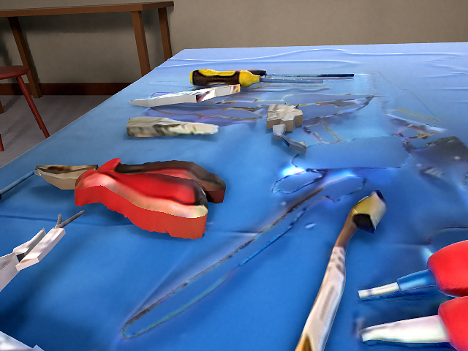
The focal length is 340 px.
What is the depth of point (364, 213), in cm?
20.8
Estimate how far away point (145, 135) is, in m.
0.373
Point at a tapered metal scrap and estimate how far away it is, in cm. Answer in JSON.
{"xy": [197, 129], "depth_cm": 36.3}
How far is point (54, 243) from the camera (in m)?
0.174
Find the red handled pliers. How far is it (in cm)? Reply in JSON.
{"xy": [158, 208], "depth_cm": 22.4}
